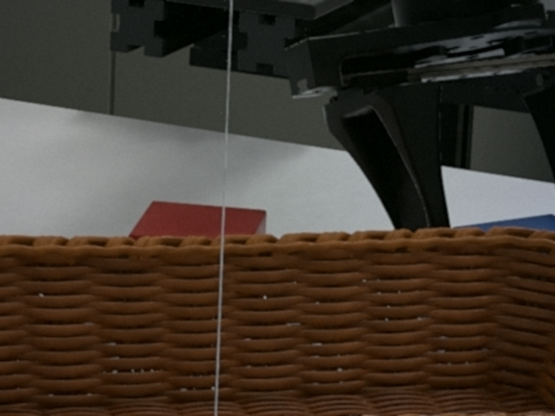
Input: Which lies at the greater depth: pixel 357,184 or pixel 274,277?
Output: pixel 357,184
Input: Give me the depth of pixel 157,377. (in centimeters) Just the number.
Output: 93.0
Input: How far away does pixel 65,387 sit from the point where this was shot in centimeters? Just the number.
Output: 92.1
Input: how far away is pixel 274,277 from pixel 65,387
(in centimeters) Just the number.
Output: 8.5
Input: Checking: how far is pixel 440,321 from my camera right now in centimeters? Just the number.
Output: 95.8
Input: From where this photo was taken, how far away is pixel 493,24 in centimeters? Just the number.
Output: 100.3
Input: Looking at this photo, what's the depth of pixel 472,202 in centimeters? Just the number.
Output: 123.3
